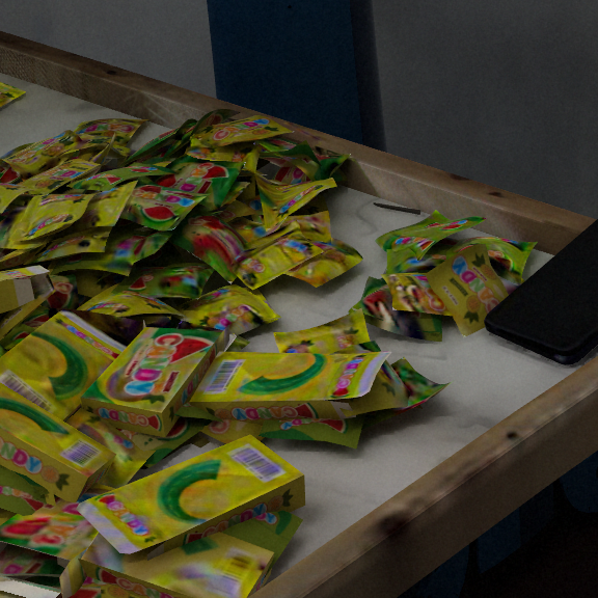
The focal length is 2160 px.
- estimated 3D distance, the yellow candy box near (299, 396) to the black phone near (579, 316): 0.2 m
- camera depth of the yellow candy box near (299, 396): 1.3 m
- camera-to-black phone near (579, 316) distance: 1.4 m
